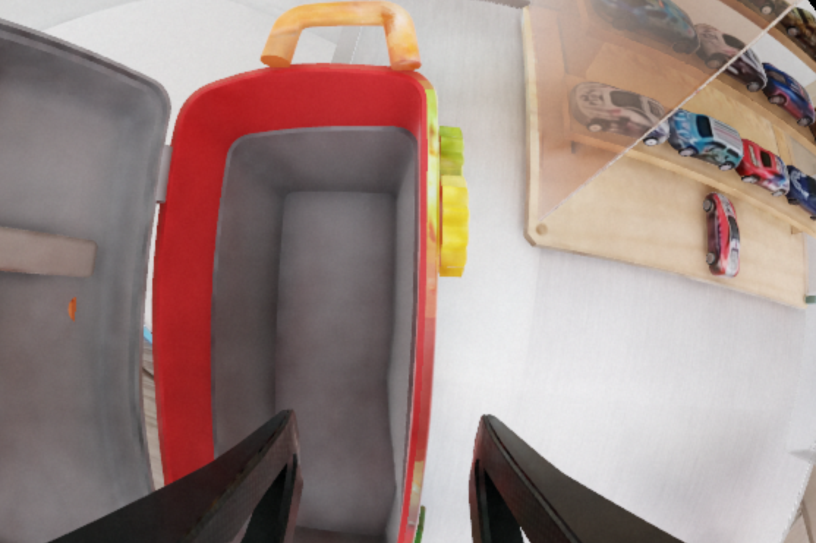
> How far is the light blue toy car seen at [683, 130] in front of your fingers, counting only the gripper's forward direction?
0.113 m
> Left or right of the claw is the spot at pixel [145, 183]?
left
> What distance is the spot at pixel [450, 163] from the camera at?
0.126 m
> How far forward, along the gripper's axis, is the spot at pixel [301, 318] from the tips of the jaws?
0.129 m
> Need to align with the light blue toy car seen at [683, 130]: what's my horizontal and vertical correction?
right: 0.177 m, up: 0.105 m
> How big is the sideways gap from the hand to the spot at pixel [301, 318], and which way?
left: 0.054 m
> Can you tell how far the spot at pixel [145, 183] is from the camera?
0.125 m
> left or right of the jaws: the spot at pixel [450, 163]
right
